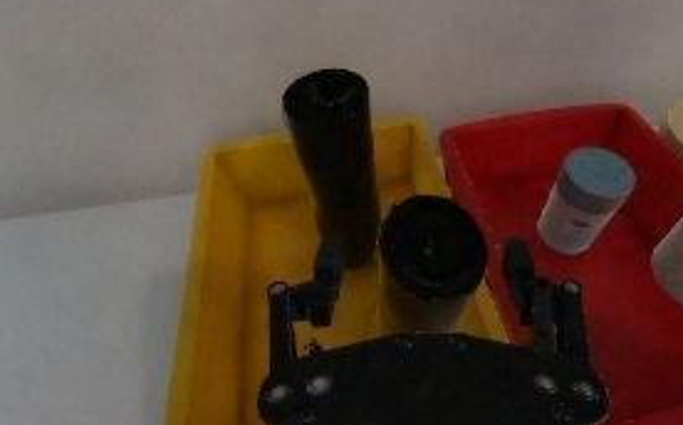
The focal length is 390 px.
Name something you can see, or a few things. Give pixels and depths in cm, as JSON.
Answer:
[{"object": "black cylinder", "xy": [308, 112], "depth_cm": 20.1}, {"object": "jar", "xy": [555, 231], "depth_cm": 28.2}]

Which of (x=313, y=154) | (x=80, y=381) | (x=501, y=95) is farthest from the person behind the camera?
(x=501, y=95)

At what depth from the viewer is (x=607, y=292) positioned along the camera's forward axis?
26.9 centimetres

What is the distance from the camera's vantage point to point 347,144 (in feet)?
0.684

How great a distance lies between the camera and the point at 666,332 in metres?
0.244

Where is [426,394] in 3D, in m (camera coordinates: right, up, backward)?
(0.024, -0.047, -0.098)

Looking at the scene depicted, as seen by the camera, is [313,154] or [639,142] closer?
[313,154]

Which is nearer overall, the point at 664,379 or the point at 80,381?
the point at 664,379

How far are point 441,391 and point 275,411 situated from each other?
4.2cm

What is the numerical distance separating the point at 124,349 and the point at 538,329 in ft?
0.996

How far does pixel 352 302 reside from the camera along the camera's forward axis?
304mm

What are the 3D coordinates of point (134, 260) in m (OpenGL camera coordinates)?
(-0.163, -0.040, -0.368)

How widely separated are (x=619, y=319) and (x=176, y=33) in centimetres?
37.8

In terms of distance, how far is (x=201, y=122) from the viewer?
34.7 centimetres

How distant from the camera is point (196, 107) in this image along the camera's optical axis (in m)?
0.335

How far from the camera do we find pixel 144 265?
363mm

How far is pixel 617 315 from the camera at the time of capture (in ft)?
0.847

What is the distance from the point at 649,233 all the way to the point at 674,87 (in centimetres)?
17.4
